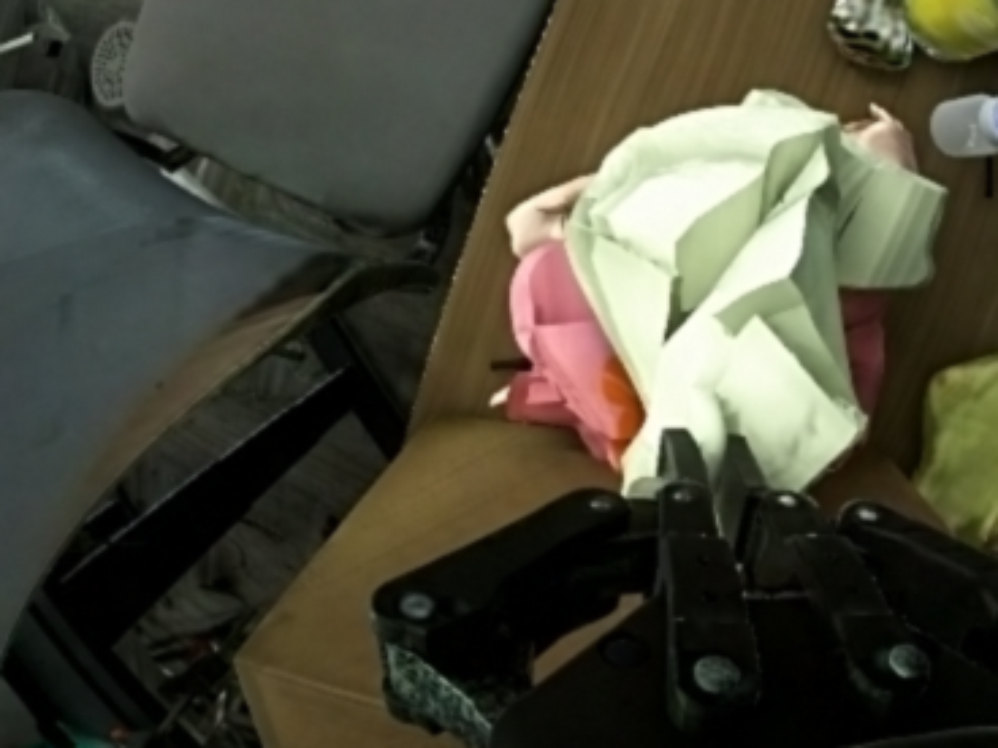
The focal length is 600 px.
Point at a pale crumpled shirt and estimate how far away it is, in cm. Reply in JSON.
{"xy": [698, 285], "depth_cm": 16.7}
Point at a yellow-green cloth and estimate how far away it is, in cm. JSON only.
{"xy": [977, 429], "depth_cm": 35.2}
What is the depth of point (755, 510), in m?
0.132
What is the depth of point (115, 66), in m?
1.089
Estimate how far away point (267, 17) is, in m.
0.505
